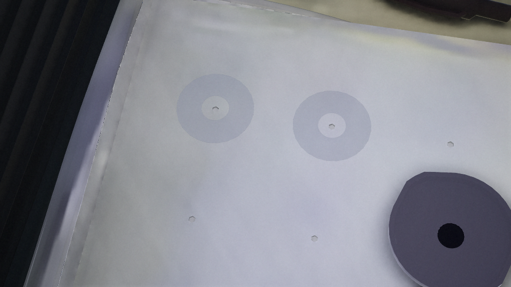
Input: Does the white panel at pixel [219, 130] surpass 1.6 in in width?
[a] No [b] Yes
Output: a
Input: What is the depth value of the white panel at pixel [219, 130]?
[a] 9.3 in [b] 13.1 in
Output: b
